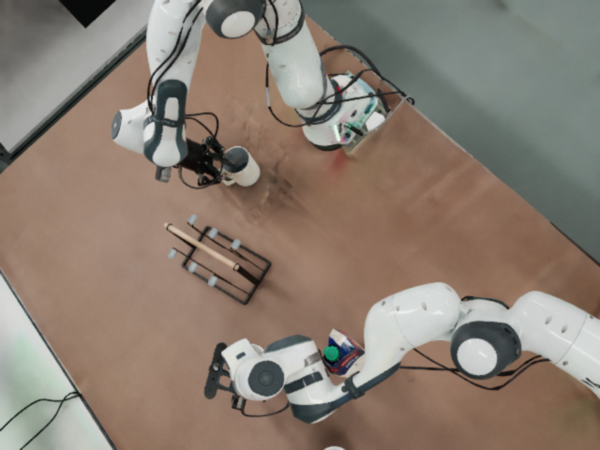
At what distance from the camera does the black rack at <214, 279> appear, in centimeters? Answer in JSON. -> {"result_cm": 177}
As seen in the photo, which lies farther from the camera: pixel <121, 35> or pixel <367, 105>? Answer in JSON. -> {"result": "pixel <121, 35>"}
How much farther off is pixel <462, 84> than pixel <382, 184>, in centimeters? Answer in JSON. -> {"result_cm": 86}
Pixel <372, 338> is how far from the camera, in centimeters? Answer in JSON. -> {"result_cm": 135}
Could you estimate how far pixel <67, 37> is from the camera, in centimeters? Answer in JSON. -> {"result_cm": 322}
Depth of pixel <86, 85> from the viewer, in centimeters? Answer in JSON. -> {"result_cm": 318}
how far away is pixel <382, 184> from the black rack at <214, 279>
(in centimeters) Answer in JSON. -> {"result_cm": 51}
